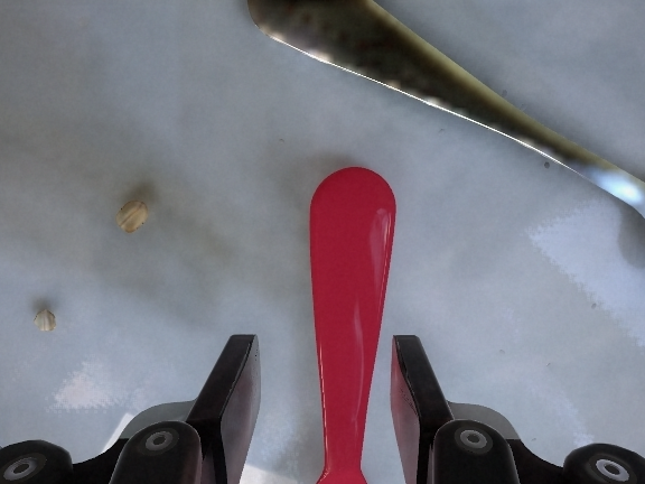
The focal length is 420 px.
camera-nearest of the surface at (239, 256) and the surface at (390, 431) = surface at (239, 256)
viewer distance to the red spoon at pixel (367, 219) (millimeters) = 105
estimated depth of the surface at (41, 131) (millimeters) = 111
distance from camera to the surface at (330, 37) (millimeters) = 94
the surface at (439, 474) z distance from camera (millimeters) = 61
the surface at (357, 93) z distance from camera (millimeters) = 103
